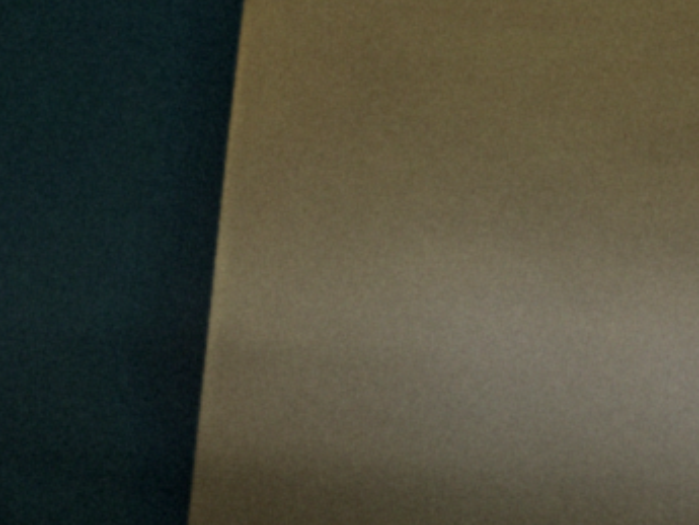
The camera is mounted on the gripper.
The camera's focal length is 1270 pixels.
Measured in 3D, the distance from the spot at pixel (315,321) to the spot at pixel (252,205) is 2.3 cm.
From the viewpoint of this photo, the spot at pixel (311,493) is 20.7 cm away.
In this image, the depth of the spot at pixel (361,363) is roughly 21.1 cm.
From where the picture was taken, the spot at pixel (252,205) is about 21.7 cm away.
